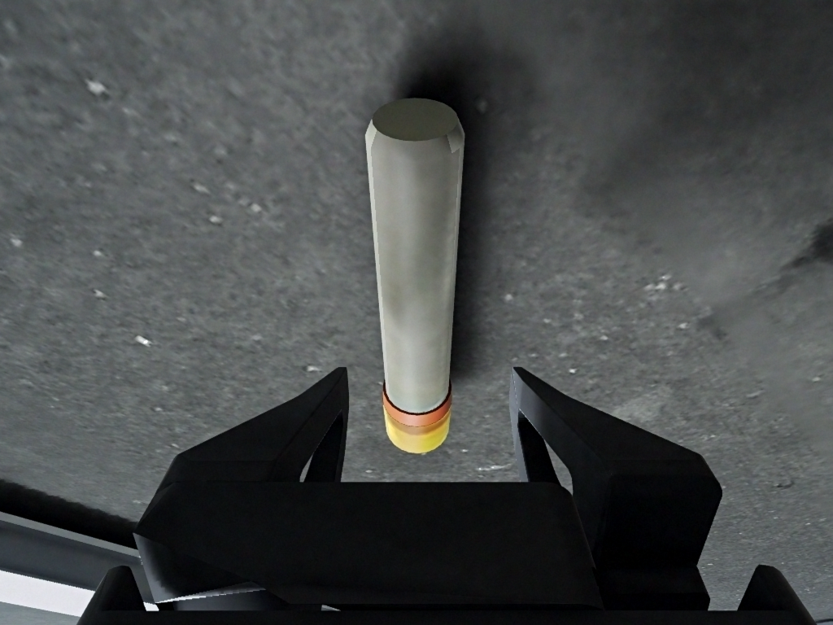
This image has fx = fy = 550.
end effector lateral offset to point column 8, row 570 - 258 mm left
Image vertical correction to aim the fingers at point column 399, row 299 - up
end-effector offset to point column 132, row 555 - 213 mm left / 247 mm down / 129 mm forward
Wrist image vertical direction from the gripper's centerline for point column 8, row 570 - down
point column 399, row 299 lateral position vs fingertips - 9 mm left
fingertip plane to point column 399, row 299 - 11 mm
point column 8, row 570 approach-axis distance ahead of gripper - 84 mm
